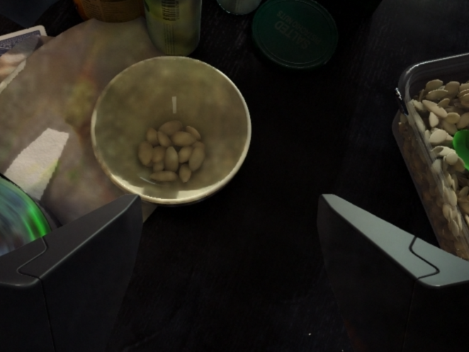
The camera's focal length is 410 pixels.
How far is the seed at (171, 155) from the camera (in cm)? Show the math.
Physical span ≈ 2.1 cm
Edge pixels: (171, 146), (171, 171)
Apparent span = 171 - 146 = 25 px
Depth = focal length * physical span / apparent span = 410 * 2.1 / 25 = 34.4 cm
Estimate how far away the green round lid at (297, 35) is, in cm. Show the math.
Physical span ≈ 8.6 cm
Edge pixels: (255, 14), (333, 53)
Apparent span = sqrt((333 - 255)^2 + (53 - 14)^2) = 87 px
Depth = focal length * physical span / apparent span = 410 * 8.6 / 87 = 40.5 cm
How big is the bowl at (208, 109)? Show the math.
Physical span ≈ 11.4 cm
Edge pixels: (116, 185), (225, 75)
Apparent span = sqrt((225 - 116)^2 + (185 - 75)^2) = 155 px
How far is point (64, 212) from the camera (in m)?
0.32
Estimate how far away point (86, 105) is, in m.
0.35
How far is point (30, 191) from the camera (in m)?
0.32
